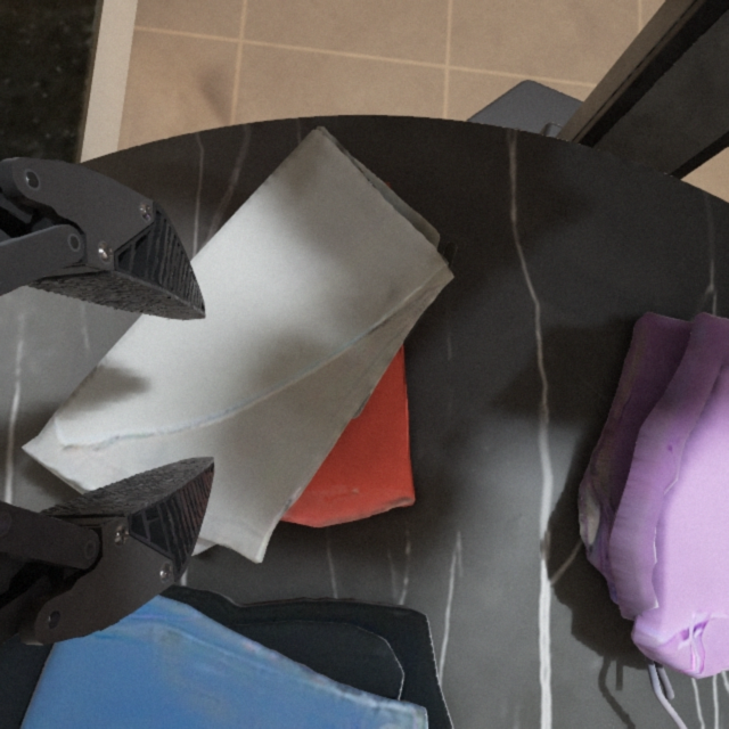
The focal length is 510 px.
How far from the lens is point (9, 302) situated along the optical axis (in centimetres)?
36.9

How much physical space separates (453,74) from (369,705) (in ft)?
4.458

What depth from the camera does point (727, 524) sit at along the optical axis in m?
0.357

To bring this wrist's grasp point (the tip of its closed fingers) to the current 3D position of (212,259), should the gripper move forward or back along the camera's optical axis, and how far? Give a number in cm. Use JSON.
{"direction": "forward", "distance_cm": 10.2}

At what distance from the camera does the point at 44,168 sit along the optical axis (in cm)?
10.7

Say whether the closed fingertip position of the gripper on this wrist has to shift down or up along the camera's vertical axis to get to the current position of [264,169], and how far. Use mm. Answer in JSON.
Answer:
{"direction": "up", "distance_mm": 162}

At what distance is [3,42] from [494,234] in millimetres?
1093

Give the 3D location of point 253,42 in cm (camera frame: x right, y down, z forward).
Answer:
(-26.9, -77.8, 123.4)

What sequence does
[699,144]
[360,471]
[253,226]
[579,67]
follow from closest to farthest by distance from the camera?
[253,226] < [360,471] < [699,144] < [579,67]

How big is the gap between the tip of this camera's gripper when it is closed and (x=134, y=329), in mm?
113

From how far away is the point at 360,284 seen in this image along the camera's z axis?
31.4cm

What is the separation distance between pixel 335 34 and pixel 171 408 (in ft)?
4.220

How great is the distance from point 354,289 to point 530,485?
0.205 m

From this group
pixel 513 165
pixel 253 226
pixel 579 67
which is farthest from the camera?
pixel 579 67

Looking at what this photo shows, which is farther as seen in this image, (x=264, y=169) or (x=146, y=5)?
(x=146, y=5)

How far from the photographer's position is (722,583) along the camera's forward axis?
1.144 feet

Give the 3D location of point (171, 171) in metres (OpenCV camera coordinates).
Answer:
(-0.148, -0.148, 0.392)

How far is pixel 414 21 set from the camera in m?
1.281

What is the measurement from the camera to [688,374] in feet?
1.166

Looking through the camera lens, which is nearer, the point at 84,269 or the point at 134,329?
the point at 84,269

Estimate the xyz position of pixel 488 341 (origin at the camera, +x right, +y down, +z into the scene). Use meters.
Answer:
(0.097, -0.018, 0.398)

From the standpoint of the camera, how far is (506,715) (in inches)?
14.36

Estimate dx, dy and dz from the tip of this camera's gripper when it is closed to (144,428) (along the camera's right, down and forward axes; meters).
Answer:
(-0.056, 0.026, 0.075)

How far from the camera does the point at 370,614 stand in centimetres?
34.0

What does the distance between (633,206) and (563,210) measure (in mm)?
62

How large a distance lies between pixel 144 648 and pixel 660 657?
12.61 inches
